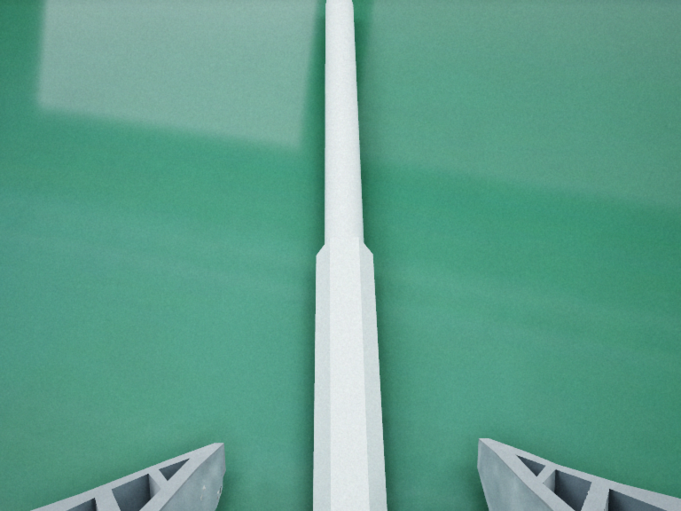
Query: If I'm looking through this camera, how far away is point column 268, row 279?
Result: about 0.146m
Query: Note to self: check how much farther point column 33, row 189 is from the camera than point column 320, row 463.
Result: about 0.052m
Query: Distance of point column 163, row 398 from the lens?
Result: about 0.129m
